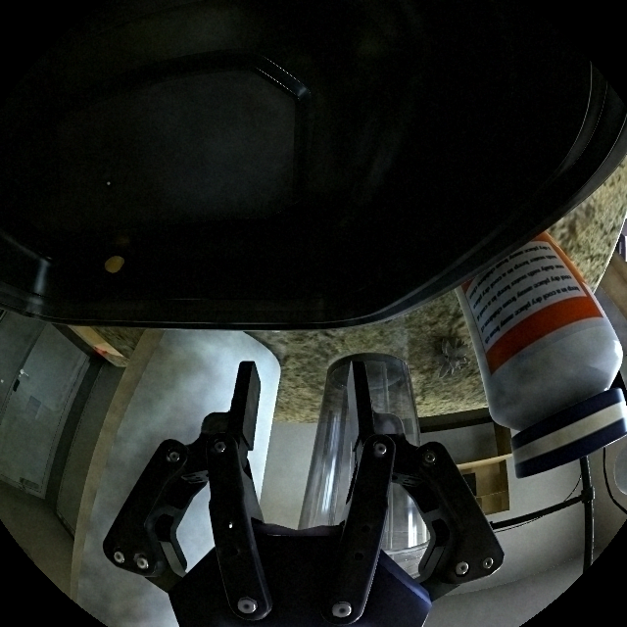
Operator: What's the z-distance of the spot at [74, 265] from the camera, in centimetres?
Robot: Close to 11.1 centimetres.
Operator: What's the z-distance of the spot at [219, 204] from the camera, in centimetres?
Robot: Close to 8.5 centimetres.
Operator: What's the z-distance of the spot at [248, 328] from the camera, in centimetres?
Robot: Close to 12.5 centimetres.
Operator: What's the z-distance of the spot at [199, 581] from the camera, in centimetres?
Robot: Close to 4.3 centimetres.
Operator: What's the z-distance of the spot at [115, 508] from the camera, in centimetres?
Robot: Close to 7.6 centimetres.
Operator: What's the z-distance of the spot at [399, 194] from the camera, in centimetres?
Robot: Close to 7.0 centimetres.
